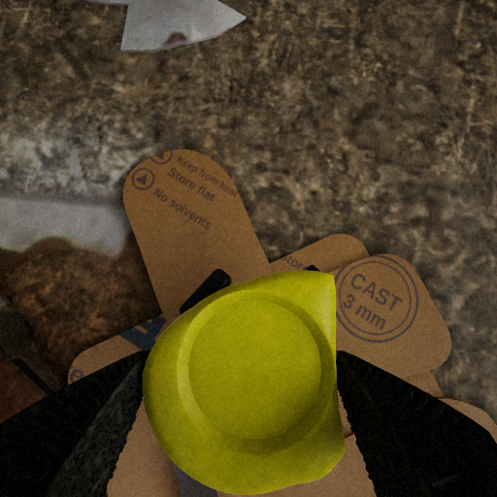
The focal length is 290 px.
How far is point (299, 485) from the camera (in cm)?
16.4
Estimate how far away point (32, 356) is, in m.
0.173
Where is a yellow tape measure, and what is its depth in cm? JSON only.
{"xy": [276, 427], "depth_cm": 10.2}
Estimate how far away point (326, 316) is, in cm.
10.5
